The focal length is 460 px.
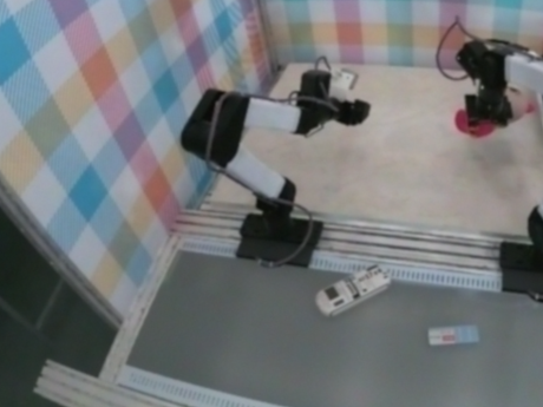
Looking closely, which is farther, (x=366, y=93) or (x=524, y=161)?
(x=366, y=93)

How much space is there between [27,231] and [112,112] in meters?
0.321

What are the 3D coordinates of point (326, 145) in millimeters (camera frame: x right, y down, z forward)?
(154, -165, 1297)

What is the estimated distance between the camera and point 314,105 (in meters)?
0.988

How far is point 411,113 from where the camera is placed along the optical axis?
1319mm

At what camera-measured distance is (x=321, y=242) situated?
41.98 inches

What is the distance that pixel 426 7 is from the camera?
1325 millimetres

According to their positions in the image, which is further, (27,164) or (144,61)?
(144,61)

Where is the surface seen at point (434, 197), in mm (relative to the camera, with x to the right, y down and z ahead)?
(400, -18, 1079)

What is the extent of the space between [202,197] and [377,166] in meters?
0.509

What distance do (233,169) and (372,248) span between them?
1.260 ft

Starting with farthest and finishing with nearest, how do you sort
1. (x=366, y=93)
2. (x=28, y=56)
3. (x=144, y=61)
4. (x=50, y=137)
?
(x=366, y=93) → (x=144, y=61) → (x=50, y=137) → (x=28, y=56)

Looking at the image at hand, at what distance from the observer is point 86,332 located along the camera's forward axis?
79.69 inches

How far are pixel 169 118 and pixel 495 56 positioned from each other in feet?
2.585

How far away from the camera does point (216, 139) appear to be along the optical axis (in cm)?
76.2

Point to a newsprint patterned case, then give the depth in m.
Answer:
[379,277], 0.927 m

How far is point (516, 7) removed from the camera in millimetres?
1198

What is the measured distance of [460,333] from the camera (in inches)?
31.94
